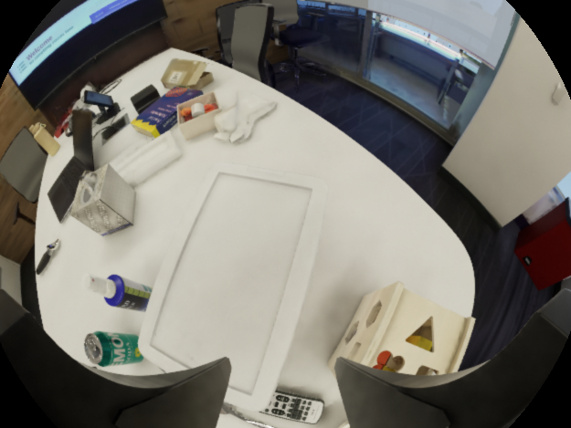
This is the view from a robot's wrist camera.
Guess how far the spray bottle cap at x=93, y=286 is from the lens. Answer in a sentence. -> The camera depth at the spray bottle cap at x=93, y=286 is 7.3 inches.
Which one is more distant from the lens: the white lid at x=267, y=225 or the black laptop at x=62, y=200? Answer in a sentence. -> Of the white lid at x=267, y=225 and the black laptop at x=62, y=200, the one farther from the camera is the black laptop.
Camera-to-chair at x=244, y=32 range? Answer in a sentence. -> The z-distance from the camera to the chair at x=244, y=32 is 36.4 inches.
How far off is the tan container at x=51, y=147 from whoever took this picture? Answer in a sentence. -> Judging by eye, the tan container at x=51, y=147 is 26.2 inches from the camera.
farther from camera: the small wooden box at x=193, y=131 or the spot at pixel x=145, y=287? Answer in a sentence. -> Between the spot at pixel x=145, y=287 and the small wooden box at x=193, y=131, the one that lies farther from the camera is the small wooden box at x=193, y=131.
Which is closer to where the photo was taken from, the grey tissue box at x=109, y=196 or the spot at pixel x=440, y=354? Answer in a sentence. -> Of the two, the grey tissue box at x=109, y=196 and the spot at pixel x=440, y=354, the one nearest the camera is the spot at pixel x=440, y=354.
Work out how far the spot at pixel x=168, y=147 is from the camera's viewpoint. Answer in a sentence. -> Along the camera's viewing axis, the spot at pixel x=168, y=147 is 20.7 inches out.
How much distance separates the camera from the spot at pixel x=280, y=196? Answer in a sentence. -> The image puts the spot at pixel x=280, y=196 at a depth of 12.0 inches.
